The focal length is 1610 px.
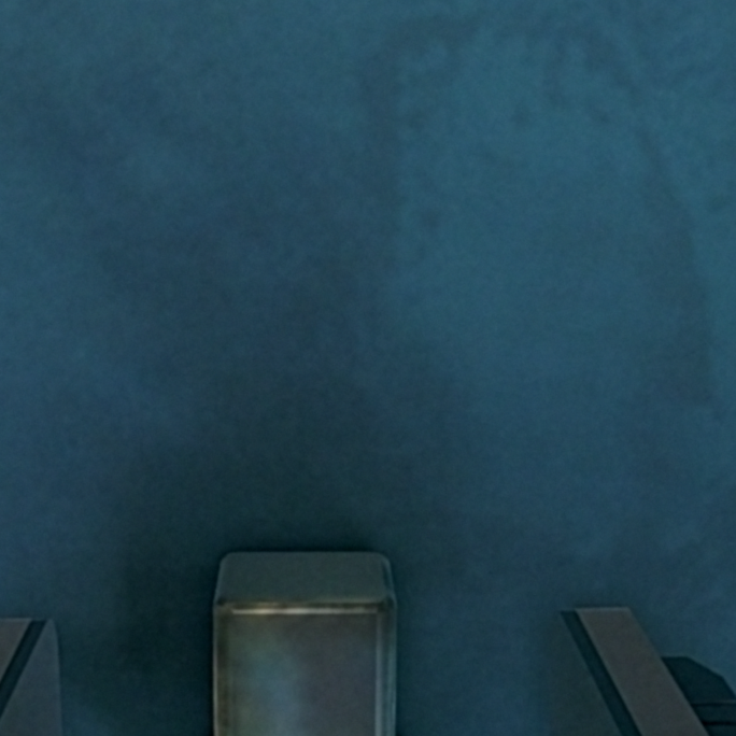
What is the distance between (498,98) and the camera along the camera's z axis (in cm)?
16.6

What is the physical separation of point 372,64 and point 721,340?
0.154 feet

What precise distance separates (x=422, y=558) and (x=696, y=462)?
0.103ft

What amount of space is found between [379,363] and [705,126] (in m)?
0.042

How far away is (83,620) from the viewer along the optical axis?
17.6 centimetres

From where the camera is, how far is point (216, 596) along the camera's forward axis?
0.159 m

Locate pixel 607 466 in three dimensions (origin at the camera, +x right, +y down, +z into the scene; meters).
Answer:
(0.026, 0.011, 0.174)

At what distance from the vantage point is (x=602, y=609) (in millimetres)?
151

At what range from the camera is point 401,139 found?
0.166 m

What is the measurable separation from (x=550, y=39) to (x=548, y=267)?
0.077 ft

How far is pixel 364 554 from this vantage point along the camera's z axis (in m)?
0.173

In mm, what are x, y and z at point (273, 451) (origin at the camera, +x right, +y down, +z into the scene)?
(-10, 9, 173)

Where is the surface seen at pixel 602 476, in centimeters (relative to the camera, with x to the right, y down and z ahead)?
(2.5, 1.2, 17.5)

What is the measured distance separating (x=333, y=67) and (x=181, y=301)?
29 mm

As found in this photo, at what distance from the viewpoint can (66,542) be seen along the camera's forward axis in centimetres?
17.4

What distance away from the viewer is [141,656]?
0.177 meters

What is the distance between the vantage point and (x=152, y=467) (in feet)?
0.566
